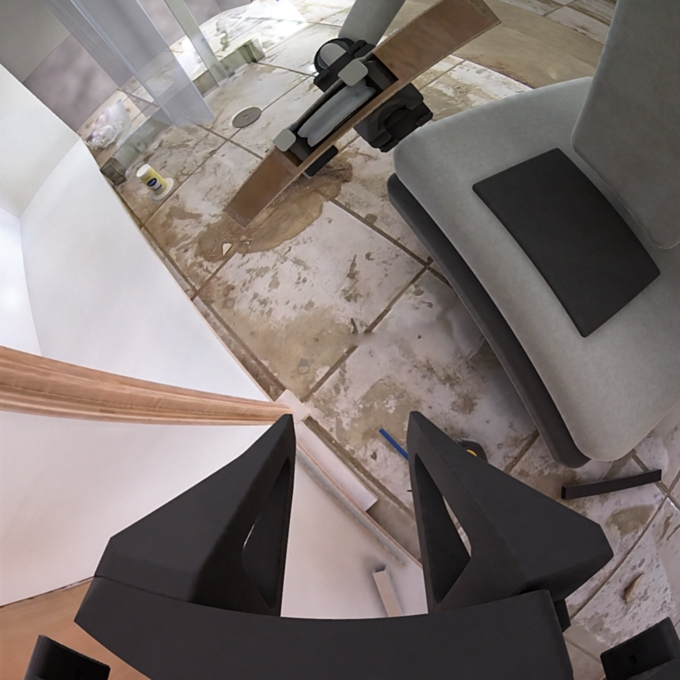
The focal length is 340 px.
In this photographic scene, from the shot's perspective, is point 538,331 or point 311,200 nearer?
point 538,331

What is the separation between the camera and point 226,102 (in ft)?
2.515

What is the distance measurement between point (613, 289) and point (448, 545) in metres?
0.322

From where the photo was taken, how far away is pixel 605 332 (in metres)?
0.259

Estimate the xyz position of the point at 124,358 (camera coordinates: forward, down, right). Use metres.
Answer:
(0.517, 0.034, -0.386)

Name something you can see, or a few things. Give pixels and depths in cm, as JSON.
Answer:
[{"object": "wooden board", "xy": [382, 72], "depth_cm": 8.1}, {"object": "black bar", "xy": [592, 486], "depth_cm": 36.9}]

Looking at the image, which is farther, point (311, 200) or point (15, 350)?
point (311, 200)

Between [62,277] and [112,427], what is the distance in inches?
29.84

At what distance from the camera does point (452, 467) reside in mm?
68

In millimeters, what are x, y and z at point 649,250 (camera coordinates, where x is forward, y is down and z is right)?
(262, -104, 358)

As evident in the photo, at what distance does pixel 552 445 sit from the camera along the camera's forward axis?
0.342 metres

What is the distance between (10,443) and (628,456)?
2.282 ft

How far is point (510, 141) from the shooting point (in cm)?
33.0

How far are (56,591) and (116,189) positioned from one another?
996 mm

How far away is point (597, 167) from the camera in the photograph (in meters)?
0.250

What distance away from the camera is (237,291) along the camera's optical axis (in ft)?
1.920

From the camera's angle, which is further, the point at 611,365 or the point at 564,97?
the point at 564,97

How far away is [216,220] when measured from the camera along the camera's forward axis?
2.108 feet
